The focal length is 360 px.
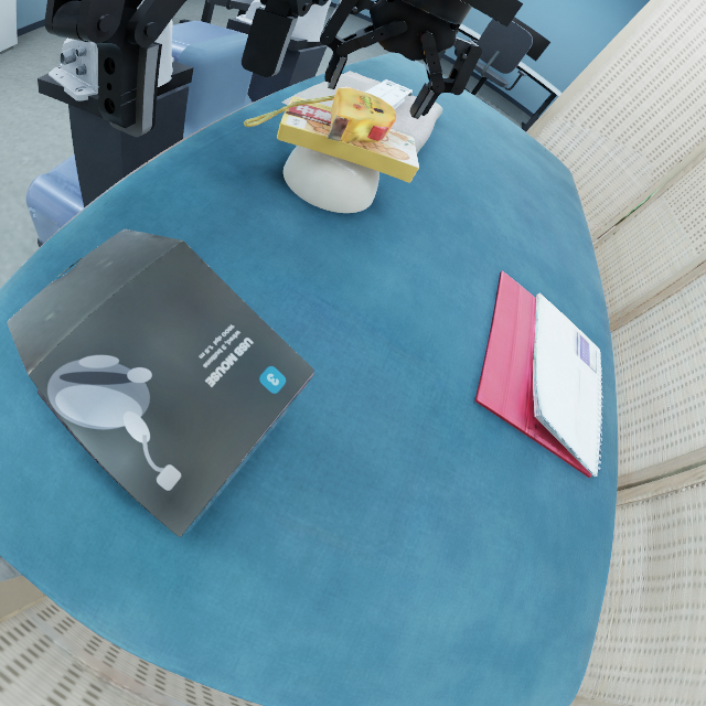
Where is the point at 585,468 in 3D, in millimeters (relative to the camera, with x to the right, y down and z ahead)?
(278, 138, 356)

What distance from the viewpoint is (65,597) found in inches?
5.62

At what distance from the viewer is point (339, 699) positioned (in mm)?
175

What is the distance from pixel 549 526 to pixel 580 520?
2.43 inches

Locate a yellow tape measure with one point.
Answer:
(348, 124)

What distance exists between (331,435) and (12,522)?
252 millimetres

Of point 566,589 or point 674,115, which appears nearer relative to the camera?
point 566,589

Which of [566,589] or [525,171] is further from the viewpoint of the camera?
[525,171]

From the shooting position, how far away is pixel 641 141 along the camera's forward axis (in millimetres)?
796

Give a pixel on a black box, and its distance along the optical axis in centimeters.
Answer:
(110, 375), 13.3 centimeters

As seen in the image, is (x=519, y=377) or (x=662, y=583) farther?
(x=662, y=583)

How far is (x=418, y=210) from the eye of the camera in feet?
1.47

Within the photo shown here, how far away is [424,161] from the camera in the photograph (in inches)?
20.62

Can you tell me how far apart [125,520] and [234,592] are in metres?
0.09

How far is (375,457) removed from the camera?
0.903 ft

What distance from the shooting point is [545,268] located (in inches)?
20.63

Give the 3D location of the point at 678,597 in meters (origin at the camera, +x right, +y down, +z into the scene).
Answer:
(0.600, 0.450, 0.356)

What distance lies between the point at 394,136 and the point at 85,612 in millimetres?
521

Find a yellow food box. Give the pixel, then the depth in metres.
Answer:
(385,159), 0.334 metres

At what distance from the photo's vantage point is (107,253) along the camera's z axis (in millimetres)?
181
